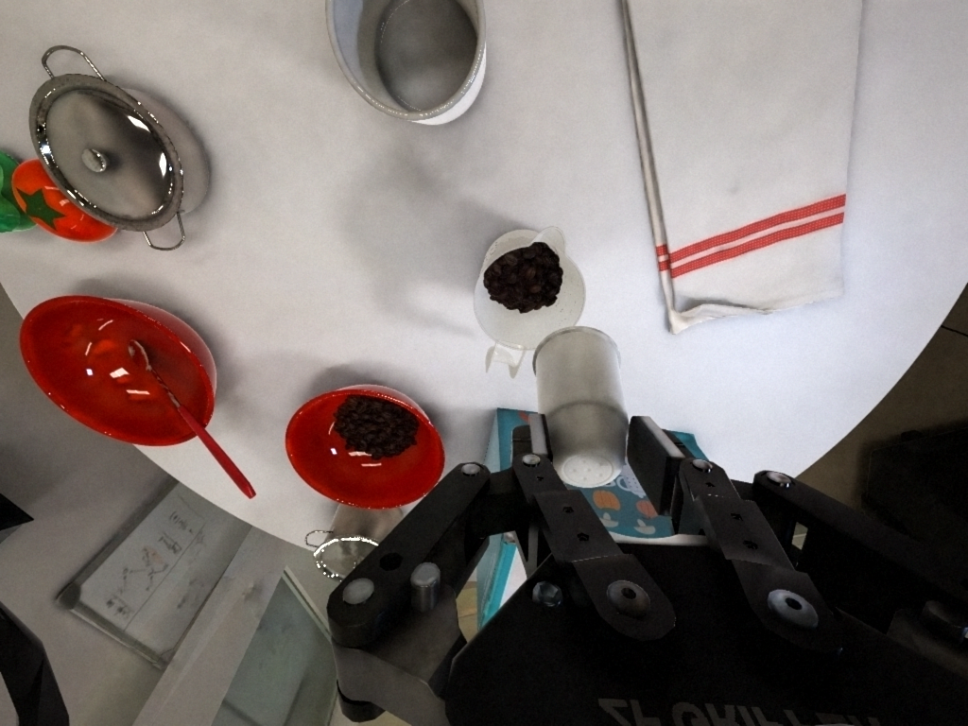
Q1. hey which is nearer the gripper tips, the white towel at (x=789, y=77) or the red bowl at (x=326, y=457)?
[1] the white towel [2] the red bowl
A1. [1] the white towel

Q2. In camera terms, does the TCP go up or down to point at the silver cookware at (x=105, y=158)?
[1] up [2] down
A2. [1] up

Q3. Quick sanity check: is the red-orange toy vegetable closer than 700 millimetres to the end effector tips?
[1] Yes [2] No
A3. [1] Yes

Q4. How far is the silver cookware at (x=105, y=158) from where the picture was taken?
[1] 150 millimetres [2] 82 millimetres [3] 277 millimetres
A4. [3] 277 millimetres

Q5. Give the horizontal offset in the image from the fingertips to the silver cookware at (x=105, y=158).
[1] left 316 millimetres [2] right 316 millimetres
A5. [1] left 316 millimetres

